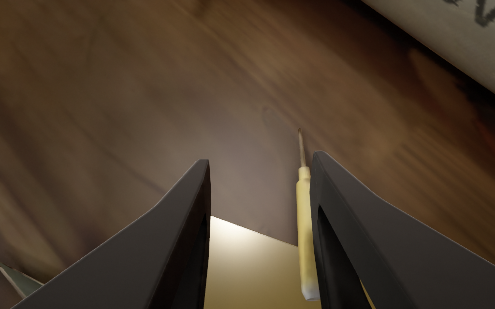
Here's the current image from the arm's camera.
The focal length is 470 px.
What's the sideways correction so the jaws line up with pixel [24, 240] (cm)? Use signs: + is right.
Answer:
-8.7
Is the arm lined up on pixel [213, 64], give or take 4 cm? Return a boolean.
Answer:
True
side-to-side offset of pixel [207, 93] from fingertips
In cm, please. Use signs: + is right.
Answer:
-2.0
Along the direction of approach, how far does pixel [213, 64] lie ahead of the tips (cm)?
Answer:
8.4
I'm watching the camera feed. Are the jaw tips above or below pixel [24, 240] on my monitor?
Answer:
Above
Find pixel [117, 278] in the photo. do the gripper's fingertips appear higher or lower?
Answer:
Higher
